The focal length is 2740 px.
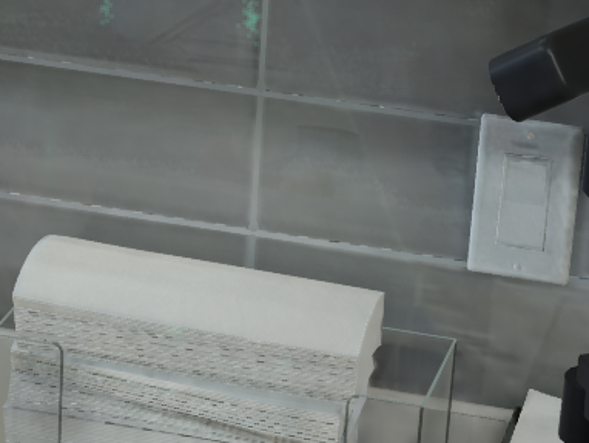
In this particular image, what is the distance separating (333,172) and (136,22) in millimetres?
170

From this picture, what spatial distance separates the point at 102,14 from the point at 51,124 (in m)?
0.09

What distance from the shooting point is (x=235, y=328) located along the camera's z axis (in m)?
1.81

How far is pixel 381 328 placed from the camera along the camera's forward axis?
1864mm

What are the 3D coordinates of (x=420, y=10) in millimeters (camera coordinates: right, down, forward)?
(84, -141, 1827)

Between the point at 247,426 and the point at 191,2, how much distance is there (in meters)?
0.29

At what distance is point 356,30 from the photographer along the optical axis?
6.046ft

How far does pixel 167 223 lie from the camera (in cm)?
192.7

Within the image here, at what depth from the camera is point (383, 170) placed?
73.78 inches

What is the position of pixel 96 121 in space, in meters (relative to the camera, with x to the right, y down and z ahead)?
(-0.138, -0.070, 1.912)

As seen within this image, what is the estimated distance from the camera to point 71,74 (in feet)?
6.25

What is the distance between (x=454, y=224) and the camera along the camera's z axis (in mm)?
1876

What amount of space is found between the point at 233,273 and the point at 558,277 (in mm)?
222

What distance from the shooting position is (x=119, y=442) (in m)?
1.87
